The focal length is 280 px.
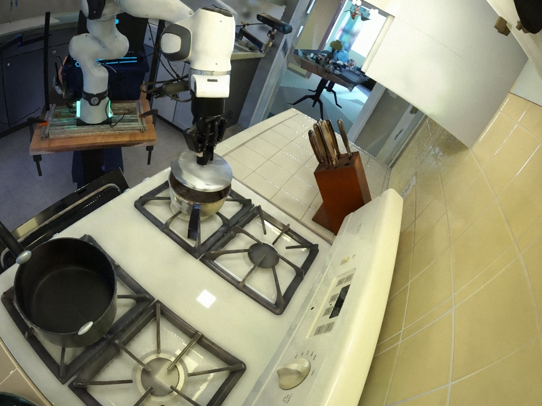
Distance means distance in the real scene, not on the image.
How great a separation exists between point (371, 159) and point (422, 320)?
44.47 inches

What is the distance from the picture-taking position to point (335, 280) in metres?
0.487

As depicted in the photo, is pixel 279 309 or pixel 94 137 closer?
pixel 279 309

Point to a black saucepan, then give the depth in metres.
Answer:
(56,277), 0.416 metres

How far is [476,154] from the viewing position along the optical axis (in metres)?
0.461

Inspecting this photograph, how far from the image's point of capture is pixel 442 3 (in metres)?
0.389

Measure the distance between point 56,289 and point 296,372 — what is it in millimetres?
444

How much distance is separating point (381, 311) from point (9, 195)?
87.61 inches

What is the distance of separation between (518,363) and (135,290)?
0.602 m

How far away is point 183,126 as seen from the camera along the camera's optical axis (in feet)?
7.843

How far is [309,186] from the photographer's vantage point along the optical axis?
97.9 centimetres

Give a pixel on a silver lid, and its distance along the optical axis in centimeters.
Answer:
(222, 174), 67.9 centimeters

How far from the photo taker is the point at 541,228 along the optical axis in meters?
0.199

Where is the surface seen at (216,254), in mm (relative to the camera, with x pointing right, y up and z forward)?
(-124, -117, 623)

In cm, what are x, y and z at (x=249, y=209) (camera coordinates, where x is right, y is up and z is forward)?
(-6.2, -1.9, 79.3)

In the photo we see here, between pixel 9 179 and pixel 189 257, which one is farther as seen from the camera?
pixel 9 179

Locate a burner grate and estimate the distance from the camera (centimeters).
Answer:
(74, 366), 34.3 centimeters

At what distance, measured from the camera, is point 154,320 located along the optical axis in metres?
0.495

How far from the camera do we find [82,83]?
113.0 cm

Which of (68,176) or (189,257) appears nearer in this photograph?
(189,257)
